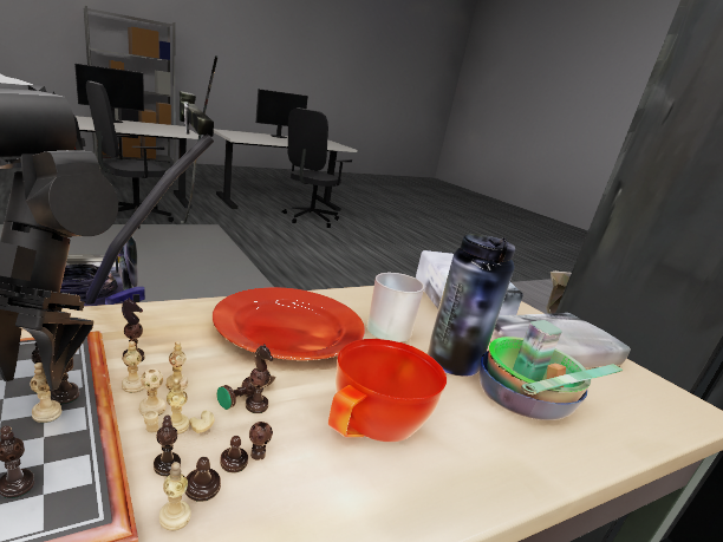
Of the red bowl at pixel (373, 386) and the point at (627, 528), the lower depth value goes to the red bowl at pixel (373, 386).
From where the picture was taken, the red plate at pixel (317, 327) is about 802 millimetres away.
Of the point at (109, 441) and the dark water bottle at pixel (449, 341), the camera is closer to the point at (109, 441).
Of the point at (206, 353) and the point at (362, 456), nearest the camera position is the point at (362, 456).
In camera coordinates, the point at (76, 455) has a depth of 421 millimetres.
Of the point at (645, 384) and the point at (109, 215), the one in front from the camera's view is the point at (109, 215).
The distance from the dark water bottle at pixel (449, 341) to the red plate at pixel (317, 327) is 227 millimetres.
